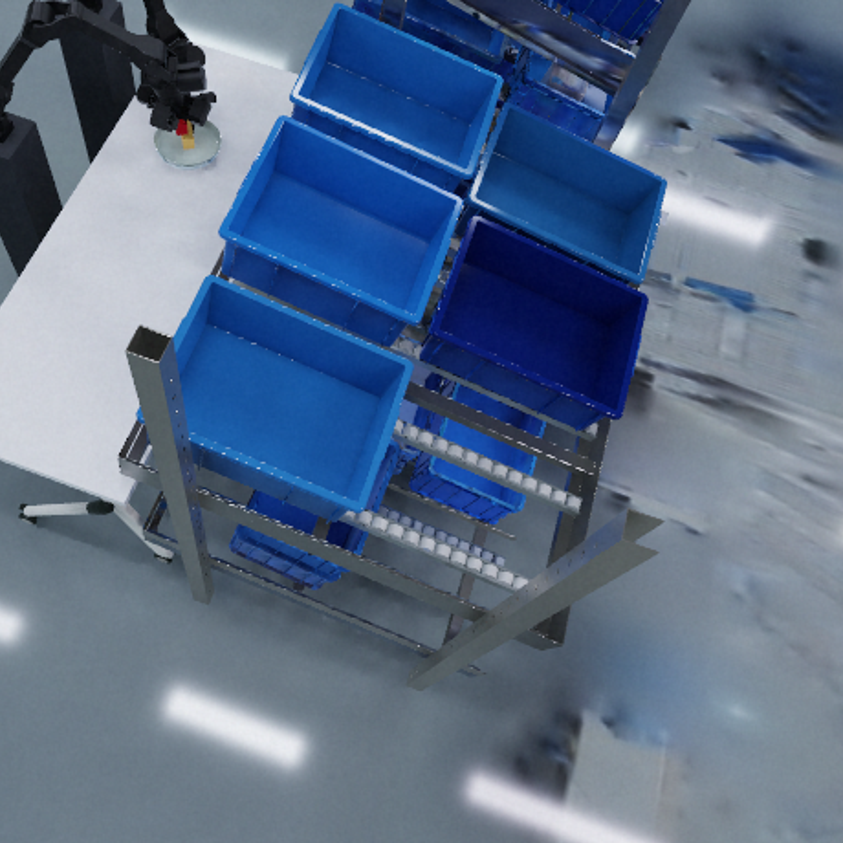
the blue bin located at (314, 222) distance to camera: 6 ft
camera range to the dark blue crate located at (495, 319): 6 ft
